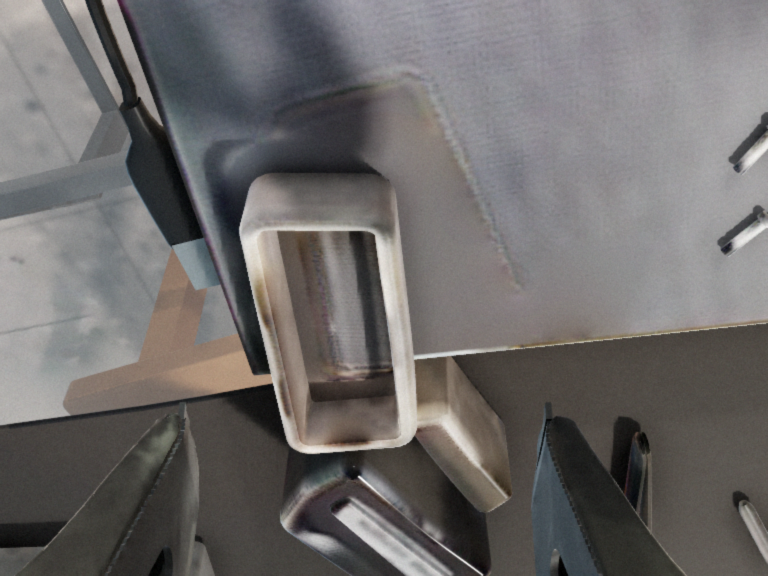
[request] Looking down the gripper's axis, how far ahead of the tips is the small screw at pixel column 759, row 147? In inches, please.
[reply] 1.8 in
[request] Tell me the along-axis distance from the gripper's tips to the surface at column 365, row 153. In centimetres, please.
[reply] 4.8 cm
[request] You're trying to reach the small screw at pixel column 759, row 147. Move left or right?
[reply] right
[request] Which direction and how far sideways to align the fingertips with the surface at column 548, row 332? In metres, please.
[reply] 0.037 m to the right
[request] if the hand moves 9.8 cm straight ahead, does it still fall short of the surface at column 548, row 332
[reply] no
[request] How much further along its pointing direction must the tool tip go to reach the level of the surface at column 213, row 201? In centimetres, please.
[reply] 4.9 cm
